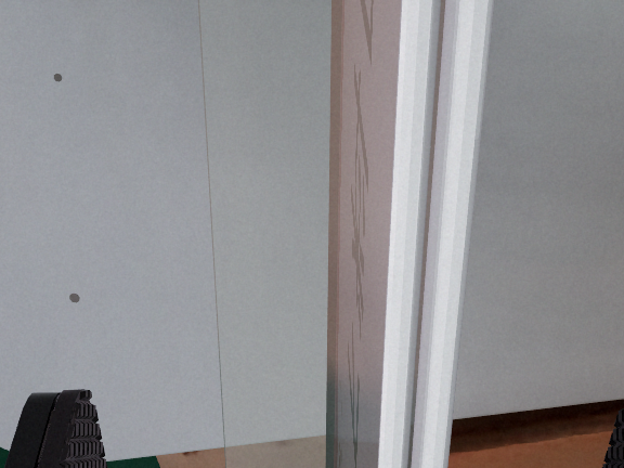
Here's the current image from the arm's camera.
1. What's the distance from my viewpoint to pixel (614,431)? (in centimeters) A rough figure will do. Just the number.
9
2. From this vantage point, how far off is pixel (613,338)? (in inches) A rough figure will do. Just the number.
15
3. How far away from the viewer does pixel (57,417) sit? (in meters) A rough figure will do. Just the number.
0.09
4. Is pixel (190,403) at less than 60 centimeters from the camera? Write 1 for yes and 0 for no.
1
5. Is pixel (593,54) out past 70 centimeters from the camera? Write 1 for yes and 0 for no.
0
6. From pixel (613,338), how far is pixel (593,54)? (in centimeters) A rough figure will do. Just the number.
11
